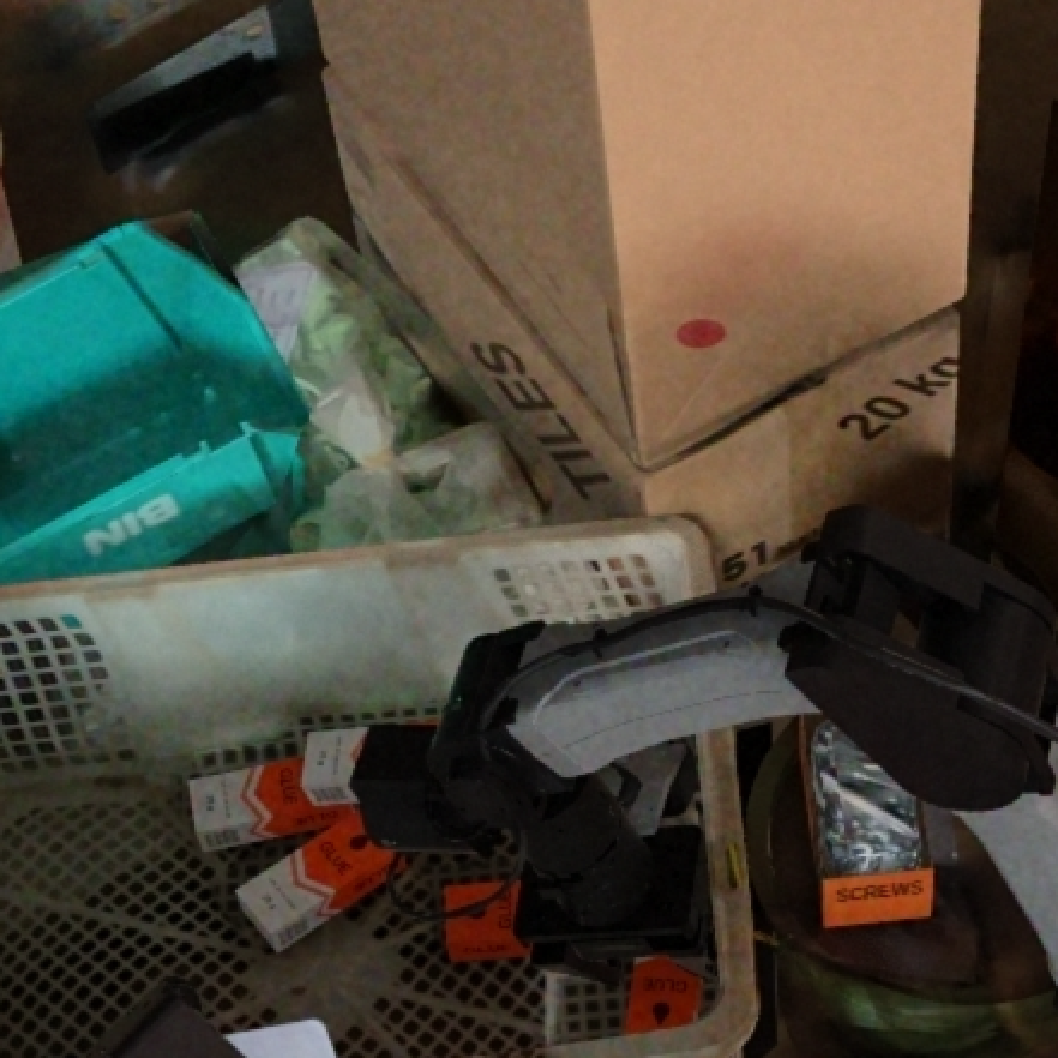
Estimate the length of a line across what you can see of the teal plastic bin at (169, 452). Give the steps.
Physical size ≈ 19.0 cm
Edge pixels: (14, 280), (167, 563)
Apparent size = √((167 - 14)² + (563 - 280)²) = 322 px
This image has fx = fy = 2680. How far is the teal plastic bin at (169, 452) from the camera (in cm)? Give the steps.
Depth = focal length × physical size / apparent size = 2680 × 19.0 / 322 = 158.1 cm
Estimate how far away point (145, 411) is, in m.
1.703
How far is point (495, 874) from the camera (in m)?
1.594
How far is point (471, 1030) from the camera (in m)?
1.539
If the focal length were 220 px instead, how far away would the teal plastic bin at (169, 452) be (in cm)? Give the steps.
Depth = focal length × physical size / apparent size = 220 × 19.0 / 322 = 13.0 cm
